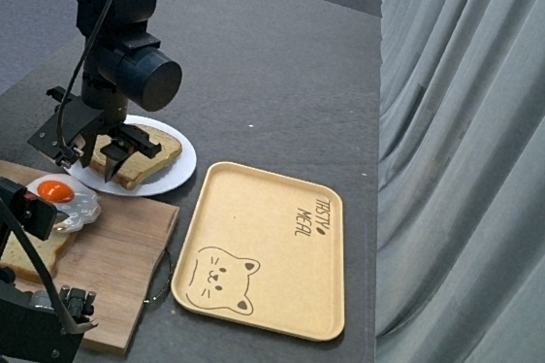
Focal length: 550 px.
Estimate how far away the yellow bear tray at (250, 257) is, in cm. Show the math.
Real size ≈ 21.9 cm
Edges: (188, 231), (343, 269)
Apparent size = √((343 - 188)² + (269 - 231)²) = 160 px
Distance from the camera = focal length × real size / apparent size = 550 × 21.9 / 160 = 75.3 cm
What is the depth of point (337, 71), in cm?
131.1
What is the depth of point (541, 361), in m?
0.357
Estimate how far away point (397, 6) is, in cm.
155.1
